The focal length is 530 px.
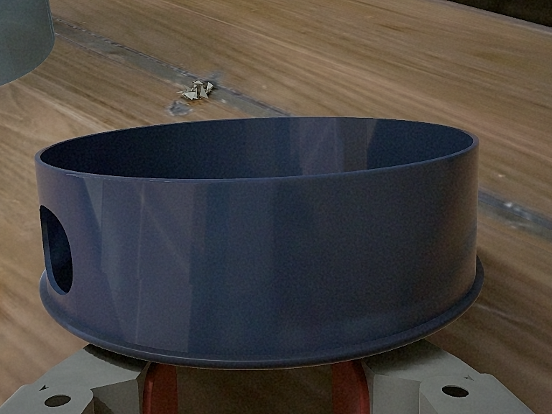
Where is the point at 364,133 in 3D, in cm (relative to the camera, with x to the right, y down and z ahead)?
(4.1, -3.4, 24.9)

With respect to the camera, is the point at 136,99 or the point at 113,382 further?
the point at 136,99

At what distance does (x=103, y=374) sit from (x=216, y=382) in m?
0.08

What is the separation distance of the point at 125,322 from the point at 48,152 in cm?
8.0

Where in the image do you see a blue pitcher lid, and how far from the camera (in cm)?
(376, 246), 13.1 cm

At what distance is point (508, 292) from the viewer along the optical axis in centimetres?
24.7

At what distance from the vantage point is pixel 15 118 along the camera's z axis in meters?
0.34

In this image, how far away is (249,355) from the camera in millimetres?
130

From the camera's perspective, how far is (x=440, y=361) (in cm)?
14.6

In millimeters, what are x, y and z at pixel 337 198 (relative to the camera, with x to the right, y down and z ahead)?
(14, -2, 125)

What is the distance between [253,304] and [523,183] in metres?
0.23

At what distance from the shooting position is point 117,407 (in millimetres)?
135

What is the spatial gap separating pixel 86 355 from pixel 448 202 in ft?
0.36

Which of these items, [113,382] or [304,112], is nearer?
[113,382]

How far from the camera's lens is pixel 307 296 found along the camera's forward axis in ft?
0.42

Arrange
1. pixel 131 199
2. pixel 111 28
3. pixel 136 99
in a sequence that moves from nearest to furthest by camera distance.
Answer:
pixel 131 199
pixel 136 99
pixel 111 28

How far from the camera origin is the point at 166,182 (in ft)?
0.40

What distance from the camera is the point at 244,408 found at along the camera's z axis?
0.656 ft
